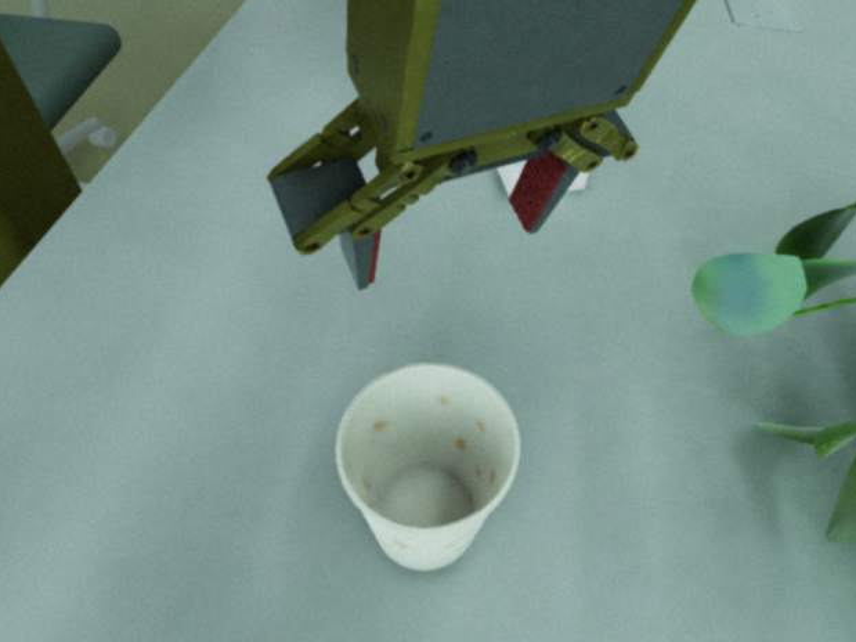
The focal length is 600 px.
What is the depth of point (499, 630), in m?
0.285
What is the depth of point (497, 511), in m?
0.321
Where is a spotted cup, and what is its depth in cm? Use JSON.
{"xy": [429, 429], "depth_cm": 30.6}
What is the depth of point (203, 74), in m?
0.563
